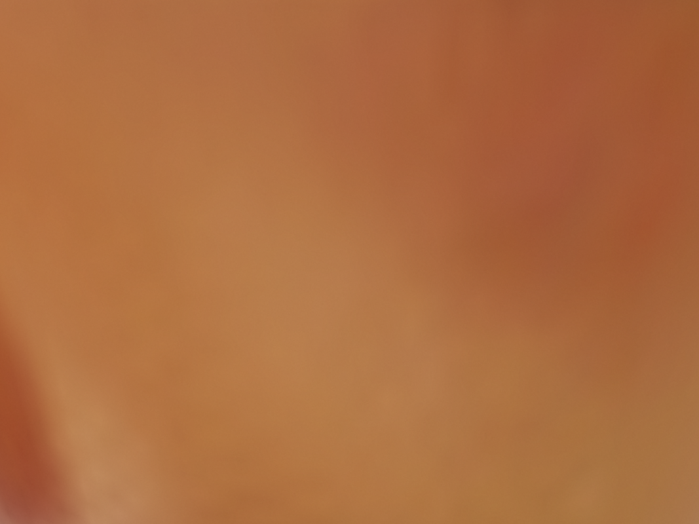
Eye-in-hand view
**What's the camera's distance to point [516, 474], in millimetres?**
Around 35 mm.

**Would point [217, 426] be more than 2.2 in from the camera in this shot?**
No.

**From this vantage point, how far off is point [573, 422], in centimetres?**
Around 3.5 cm.

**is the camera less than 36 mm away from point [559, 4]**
Yes.

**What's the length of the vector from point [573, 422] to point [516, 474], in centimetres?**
Around 0.4 cm.

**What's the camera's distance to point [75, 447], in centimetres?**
Around 3.6 cm.

